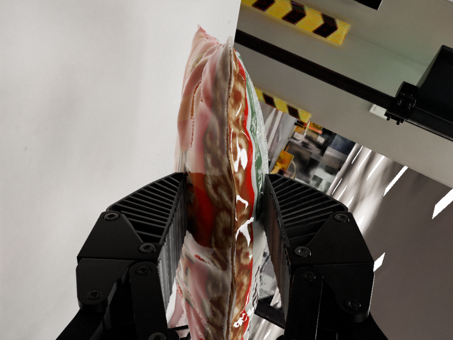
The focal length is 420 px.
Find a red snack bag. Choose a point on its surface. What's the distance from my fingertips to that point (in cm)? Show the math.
Where the fingertips would meet: at (225, 197), depth ~ 19.4 cm
Red snack bag: at (234, 121), depth ~ 14.6 cm
Forward = object depth - fingertip depth = 14.6 - 19.4 = -4.8 cm
Right of the fingertips ~ 0.3 cm
Down from the fingertips ~ -2.9 cm
Total distance = sqrt(forward**2 + right**2 + down**2) = sqrt((-4.8)**2 + 0.3**2 + (-2.9)**2) = 5.6 cm
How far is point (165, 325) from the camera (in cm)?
10.0
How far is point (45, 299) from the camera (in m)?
0.458
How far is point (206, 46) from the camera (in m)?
0.236
